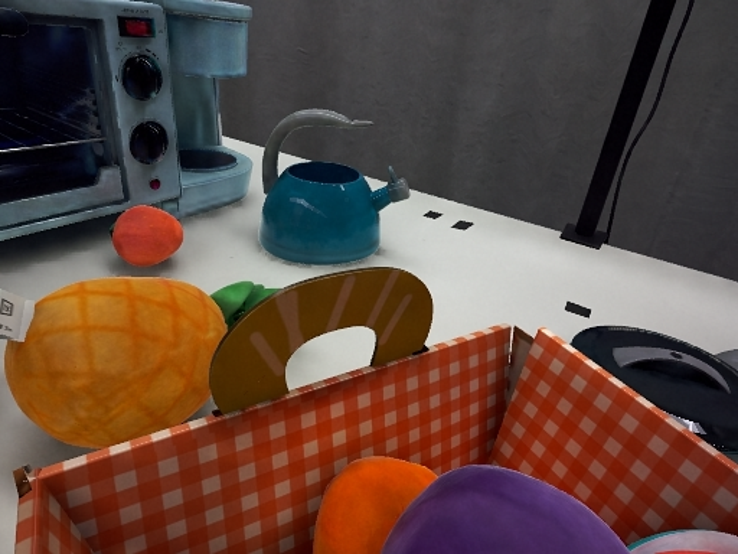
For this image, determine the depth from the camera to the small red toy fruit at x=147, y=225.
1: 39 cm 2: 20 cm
1
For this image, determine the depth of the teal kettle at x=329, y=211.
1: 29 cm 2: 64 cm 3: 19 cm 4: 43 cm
4
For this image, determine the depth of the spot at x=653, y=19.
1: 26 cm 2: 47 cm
2
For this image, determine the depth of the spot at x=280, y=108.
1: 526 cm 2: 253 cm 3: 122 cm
3
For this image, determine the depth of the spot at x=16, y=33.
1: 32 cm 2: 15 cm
1
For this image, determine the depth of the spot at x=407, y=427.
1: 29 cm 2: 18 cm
2
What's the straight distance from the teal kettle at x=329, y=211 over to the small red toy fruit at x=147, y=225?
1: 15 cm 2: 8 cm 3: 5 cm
1
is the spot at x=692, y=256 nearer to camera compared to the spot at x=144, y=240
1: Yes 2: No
2
